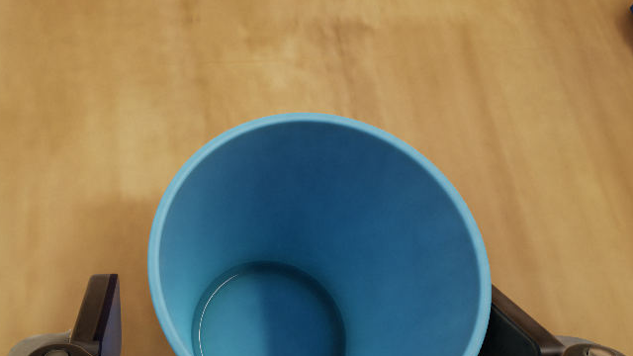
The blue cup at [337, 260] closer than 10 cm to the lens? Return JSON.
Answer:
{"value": false}
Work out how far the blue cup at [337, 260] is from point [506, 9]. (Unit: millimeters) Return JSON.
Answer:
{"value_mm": 167}
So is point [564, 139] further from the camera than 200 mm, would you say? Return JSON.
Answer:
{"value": true}
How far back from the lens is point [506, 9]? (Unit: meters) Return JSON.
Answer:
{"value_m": 0.309}
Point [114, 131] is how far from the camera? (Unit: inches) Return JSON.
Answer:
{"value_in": 9.3}
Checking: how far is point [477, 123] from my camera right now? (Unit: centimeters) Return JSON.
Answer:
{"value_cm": 27.5}
